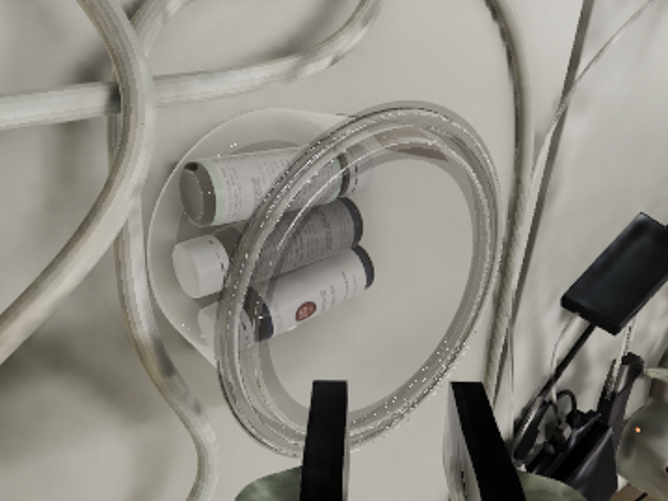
The z-distance from the camera to the black box near (x=613, y=282) is 17.6 inches.
The depth of the spot at pixel (x=432, y=436) is 15.6 inches.
Between the black box near (x=613, y=282) and the container near (x=181, y=282), the distance is 14.0 inches.
The depth of the container near (x=181, y=282) is 8.0 inches.
Taking depth into account, the spot at pixel (x=566, y=498) and the spot at pixel (x=6, y=330) are 5.2 inches apart.
Comparing the spot at pixel (x=566, y=498) and the spot at pixel (x=64, y=202), the smaller distance from the camera belongs to the spot at pixel (x=566, y=498).
